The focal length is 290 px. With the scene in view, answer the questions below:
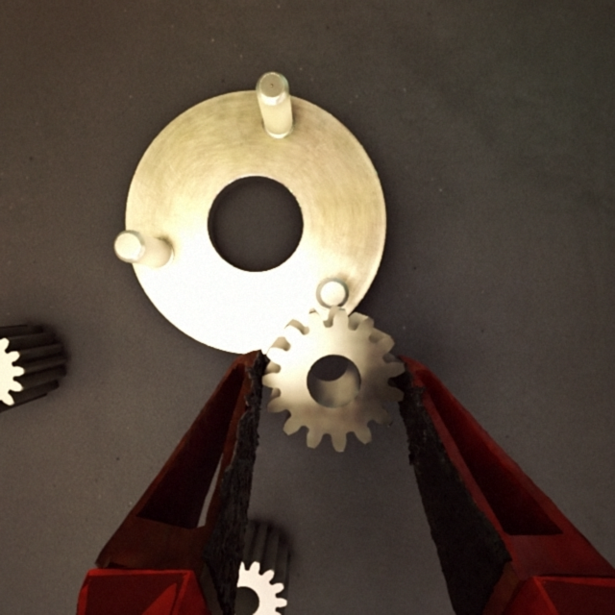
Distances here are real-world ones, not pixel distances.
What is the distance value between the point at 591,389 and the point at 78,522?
0.985 feet

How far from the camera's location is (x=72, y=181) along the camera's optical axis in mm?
159

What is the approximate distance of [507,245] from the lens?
15.7 centimetres

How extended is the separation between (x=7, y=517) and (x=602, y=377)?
34.7 centimetres

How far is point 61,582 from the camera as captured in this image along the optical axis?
6.56 inches

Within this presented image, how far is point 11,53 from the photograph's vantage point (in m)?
0.157

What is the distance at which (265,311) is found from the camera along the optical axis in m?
0.152

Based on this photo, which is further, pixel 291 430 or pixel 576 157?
pixel 576 157

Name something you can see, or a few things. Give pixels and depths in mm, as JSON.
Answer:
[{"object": "silver carrier plate", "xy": [282, 131], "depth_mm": 145}, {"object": "silver gear", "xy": [357, 406], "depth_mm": 84}]

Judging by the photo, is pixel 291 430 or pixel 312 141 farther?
pixel 312 141

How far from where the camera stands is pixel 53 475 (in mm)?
165

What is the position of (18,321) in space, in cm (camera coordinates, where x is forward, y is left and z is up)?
(16.2, 16.3, -0.8)

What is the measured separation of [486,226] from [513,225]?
0.048 ft

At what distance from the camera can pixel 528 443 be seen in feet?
0.527

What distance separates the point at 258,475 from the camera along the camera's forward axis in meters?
0.163

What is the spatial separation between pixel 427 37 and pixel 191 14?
5.03 inches

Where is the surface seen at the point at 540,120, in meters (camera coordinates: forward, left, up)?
(0.155, -0.126, 0.101)
